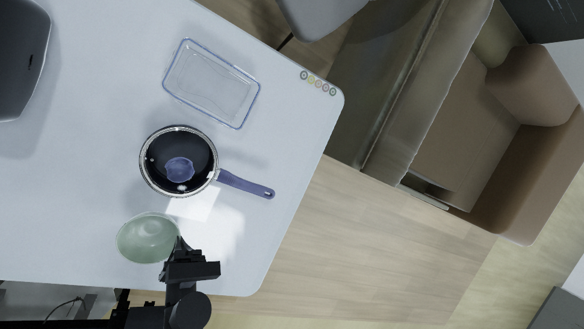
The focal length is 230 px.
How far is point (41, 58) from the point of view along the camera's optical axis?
0.392 metres

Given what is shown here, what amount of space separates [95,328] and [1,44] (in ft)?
2.626

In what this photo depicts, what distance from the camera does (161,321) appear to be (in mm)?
660

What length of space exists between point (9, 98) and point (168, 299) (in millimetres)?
465

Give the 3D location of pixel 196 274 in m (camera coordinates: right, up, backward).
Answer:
(-0.174, -0.192, -0.396)

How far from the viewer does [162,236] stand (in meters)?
0.565

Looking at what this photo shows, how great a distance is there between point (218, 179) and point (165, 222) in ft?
0.568

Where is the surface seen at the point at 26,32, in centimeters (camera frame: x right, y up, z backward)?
(-46.0, 22.6, -34.9)

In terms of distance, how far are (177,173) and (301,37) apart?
0.742 metres

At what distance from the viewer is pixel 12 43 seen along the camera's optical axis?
33.0 cm

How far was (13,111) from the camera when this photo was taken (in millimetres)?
388

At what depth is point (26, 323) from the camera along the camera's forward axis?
613 mm

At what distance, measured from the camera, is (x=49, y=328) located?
0.627 metres

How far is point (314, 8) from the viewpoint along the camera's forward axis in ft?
2.875

